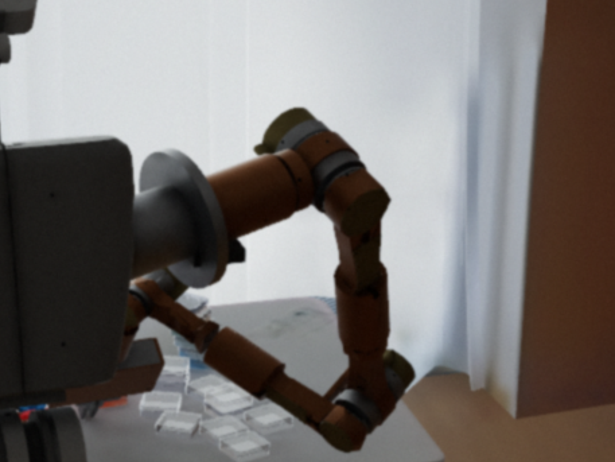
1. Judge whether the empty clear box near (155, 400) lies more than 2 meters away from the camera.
Yes
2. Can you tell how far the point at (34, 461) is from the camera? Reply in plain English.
2.42 meters from the camera.
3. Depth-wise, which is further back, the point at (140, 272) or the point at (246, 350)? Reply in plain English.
Probably the point at (246, 350).
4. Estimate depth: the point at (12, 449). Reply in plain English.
Maybe 2.40 meters.
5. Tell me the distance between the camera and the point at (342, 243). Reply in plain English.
Close to 2.61 meters.
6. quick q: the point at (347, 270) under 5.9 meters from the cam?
Yes
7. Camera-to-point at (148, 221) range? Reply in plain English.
I'd say 2.45 meters.
